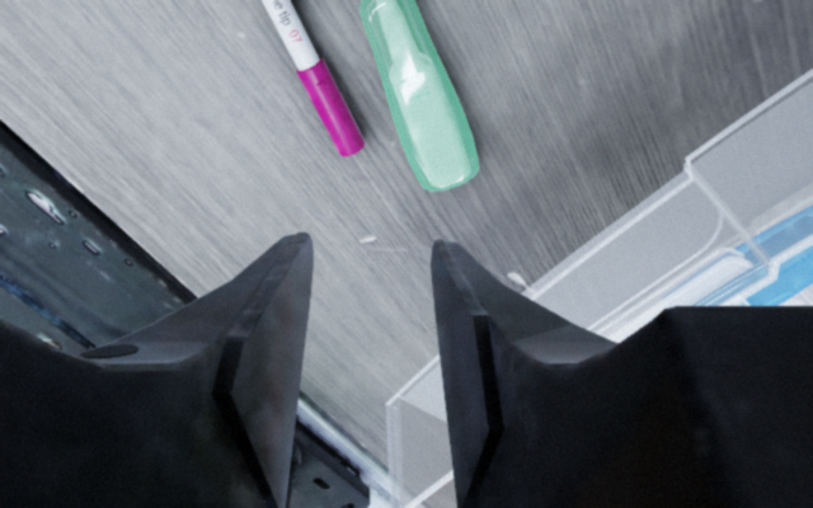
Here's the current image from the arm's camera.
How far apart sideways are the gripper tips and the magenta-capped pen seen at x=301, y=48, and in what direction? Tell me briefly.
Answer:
2.8 centimeters to the left.
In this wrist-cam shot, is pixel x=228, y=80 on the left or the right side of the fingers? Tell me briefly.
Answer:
Should be left.
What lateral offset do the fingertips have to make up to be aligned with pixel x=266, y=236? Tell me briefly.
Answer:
Maybe 5.8 centimeters to the left.
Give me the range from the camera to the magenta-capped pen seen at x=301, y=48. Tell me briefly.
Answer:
22.8 centimeters, roughly.
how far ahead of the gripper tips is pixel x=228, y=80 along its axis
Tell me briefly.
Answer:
11.3 centimeters ahead.
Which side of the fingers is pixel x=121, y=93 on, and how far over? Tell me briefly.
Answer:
It's 10.5 centimeters to the left.
